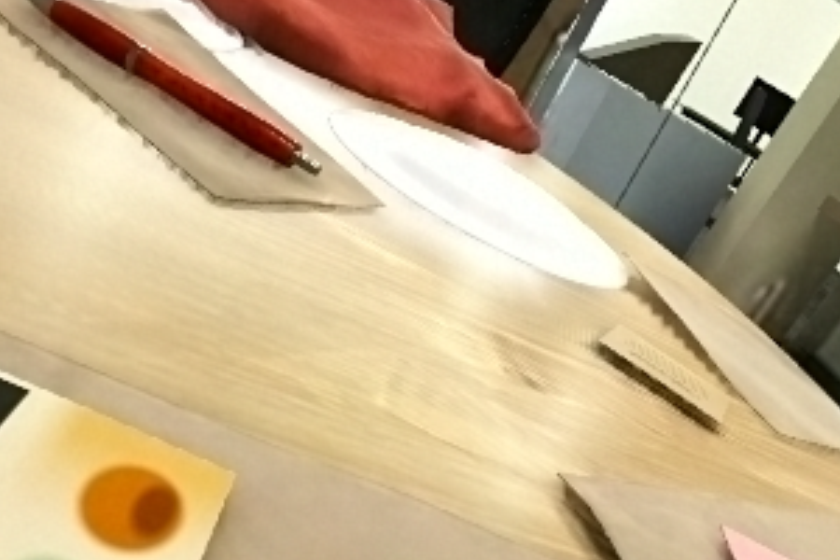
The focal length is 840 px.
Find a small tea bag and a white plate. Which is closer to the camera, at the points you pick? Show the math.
Small tea bag: pixel (88, 525), depth ≈ 12.8 cm
White plate: pixel (385, 149), depth ≈ 43.5 cm
Comparison: 12.8 < 43.5
Closer to the camera: small tea bag
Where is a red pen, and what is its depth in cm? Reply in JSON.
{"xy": [71, 15], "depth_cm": 33.0}
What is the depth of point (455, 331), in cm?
29.1
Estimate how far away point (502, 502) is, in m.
0.212
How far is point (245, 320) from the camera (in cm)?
22.3
